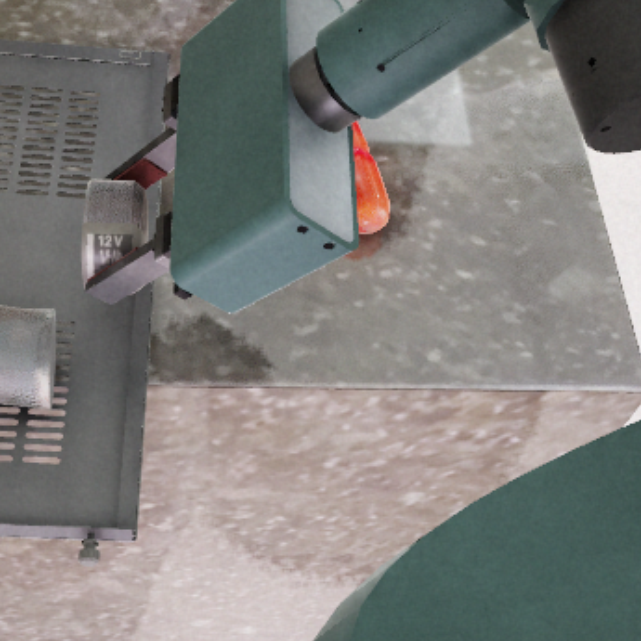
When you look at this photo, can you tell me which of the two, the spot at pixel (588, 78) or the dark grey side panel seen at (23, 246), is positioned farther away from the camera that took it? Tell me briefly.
The dark grey side panel seen at (23, 246) lies farther out.
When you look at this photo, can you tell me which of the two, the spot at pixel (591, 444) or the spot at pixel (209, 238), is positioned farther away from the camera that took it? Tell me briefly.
The spot at pixel (209, 238) lies farther out.
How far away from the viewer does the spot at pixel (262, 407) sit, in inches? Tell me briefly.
That's 26.2 inches.
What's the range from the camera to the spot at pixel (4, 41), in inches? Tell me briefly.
Depth: 29.7 inches.
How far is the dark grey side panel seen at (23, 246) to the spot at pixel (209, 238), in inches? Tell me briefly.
I get 8.5 inches.
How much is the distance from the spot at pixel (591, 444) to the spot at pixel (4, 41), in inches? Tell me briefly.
Approximately 22.5 inches.
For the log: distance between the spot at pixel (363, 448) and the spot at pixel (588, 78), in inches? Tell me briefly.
It comes to 14.0 inches.
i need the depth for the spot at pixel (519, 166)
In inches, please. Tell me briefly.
30.0 inches or so.
